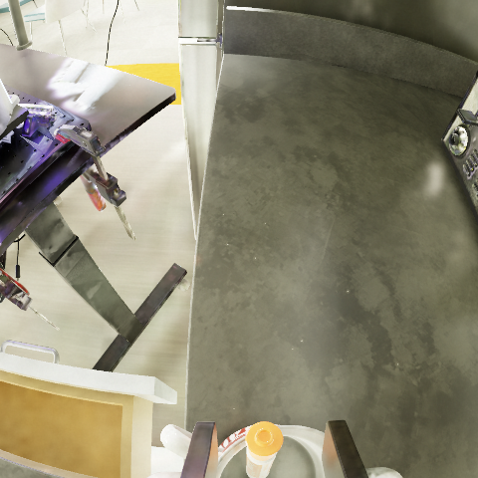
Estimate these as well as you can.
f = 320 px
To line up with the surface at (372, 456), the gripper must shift right.
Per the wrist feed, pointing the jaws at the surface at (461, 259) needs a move up.
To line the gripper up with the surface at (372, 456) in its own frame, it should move 99 millimeters right and 129 millimeters down.
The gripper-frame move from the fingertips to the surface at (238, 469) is 20 millimeters left, 117 millimeters down and 91 millimeters forward.
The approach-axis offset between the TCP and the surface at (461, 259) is 248 millimeters.
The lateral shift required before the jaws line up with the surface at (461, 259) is 258 millimeters right.
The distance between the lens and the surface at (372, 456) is 225 millimeters.
